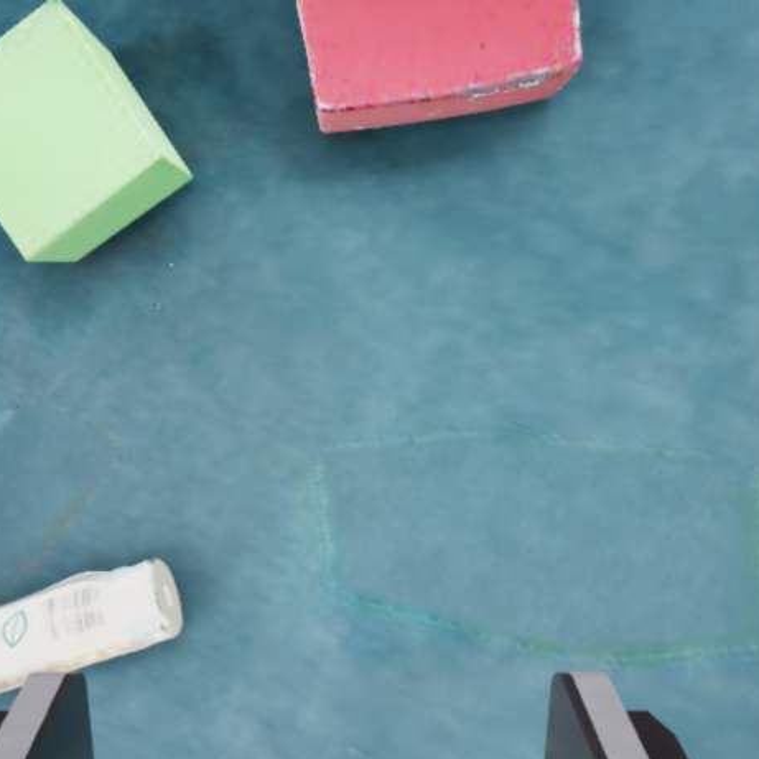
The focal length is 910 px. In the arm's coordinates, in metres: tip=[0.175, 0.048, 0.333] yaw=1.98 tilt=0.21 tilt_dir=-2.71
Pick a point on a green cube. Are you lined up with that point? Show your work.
Green cube: at (20, 134)
Going straight down, the gripper lands at: (332, 428)
Offset right in the picture: about -0.120 m
Offset up in the picture: about 0.126 m
Picture right, in the arm's axes = (cos(yaw), sin(yaw)) = (cos(1.98), sin(1.98)) = (-0.398, 0.917)
Picture up, in the arm's axes = (-sin(yaw), cos(yaw)) = (-0.917, -0.398)
Move = offset right * picture right + offset up * picture up = -0.120 * (-0.398, 0.917) + 0.126 * (-0.917, -0.398) = (-0.068, -0.160) m
New position = tip + move = (0.175, 0.048) + (-0.068, -0.160) = (0.107, -0.112) m
Length of the move = sqrt((-0.068)^2 + (-0.160)^2) = 0.174 m
Lined up (within 0.02 m)? 0.174 >= 0.02, so no
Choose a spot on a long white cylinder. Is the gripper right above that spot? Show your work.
Long white cylinder: at (50, 634)
Going straight down, the gripper lands at: (332, 428)
Offset right in the picture: about -0.126 m
Offset up in the picture: about -0.087 m
Picture right, in the arm's axes = (cos(yaw), sin(yaw)) = (cos(1.98), sin(1.98)) = (-0.398, 0.917)
Picture up, in the arm's axes = (-sin(yaw), cos(yaw)) = (-0.917, -0.398)
Move = offset right * picture right + offset up * picture up = -0.126 * (-0.398, 0.917) + (-0.087) * (-0.917, -0.398) = (0.130, -0.081) m
New position = tip + move = (0.175, 0.048) + (0.130, -0.081) = (0.305, -0.033) m
Length of the move = sqrt(0.130^2 + (-0.081)^2) = 0.153 m
Lined up (within 0.02 m)? 0.153 >= 0.02, so no
